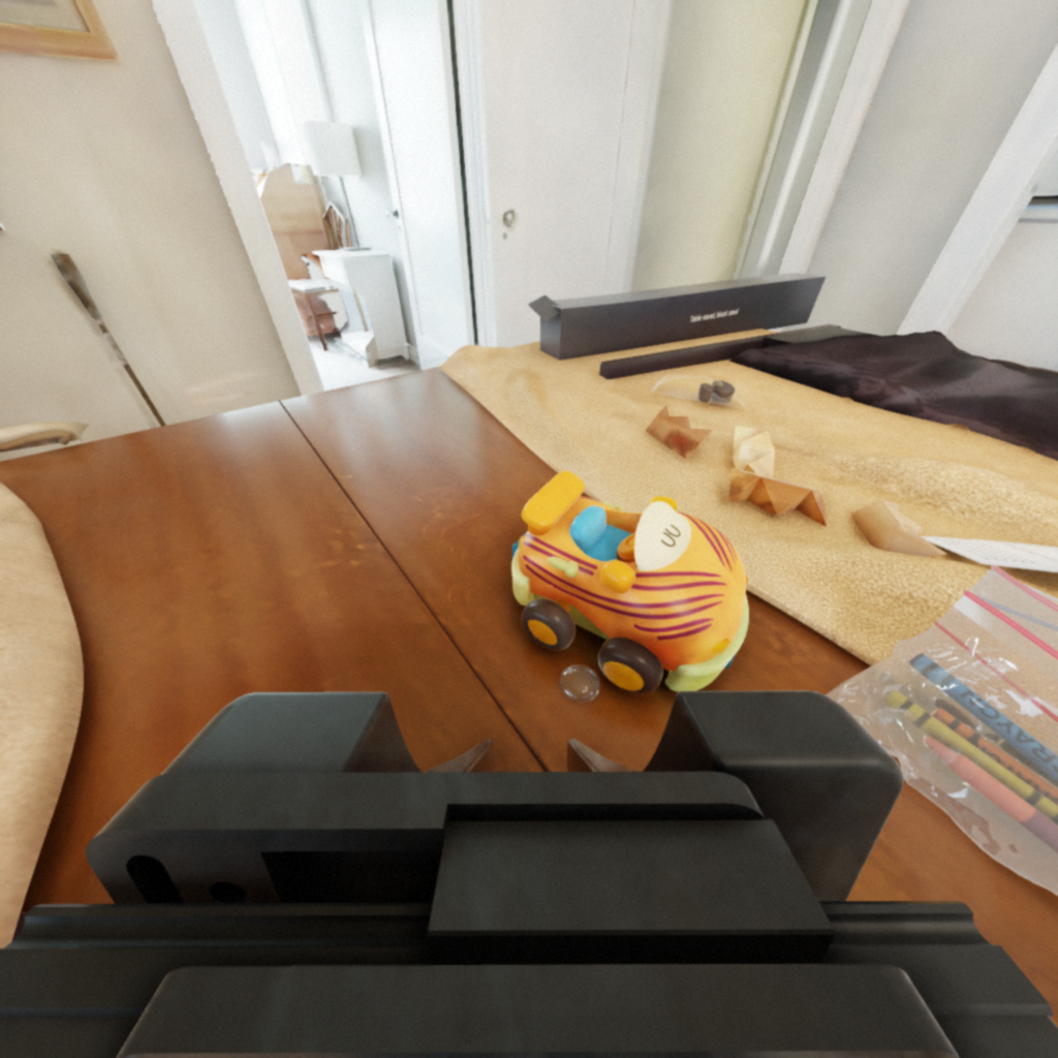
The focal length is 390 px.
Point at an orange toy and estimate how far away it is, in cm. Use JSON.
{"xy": [674, 583], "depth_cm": 16.4}
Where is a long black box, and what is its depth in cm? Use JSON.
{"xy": [651, 319], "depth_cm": 58.8}
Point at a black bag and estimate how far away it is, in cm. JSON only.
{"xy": [889, 378], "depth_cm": 41.8}
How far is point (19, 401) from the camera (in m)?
1.179
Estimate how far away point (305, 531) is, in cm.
28.2
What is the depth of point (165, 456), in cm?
36.9
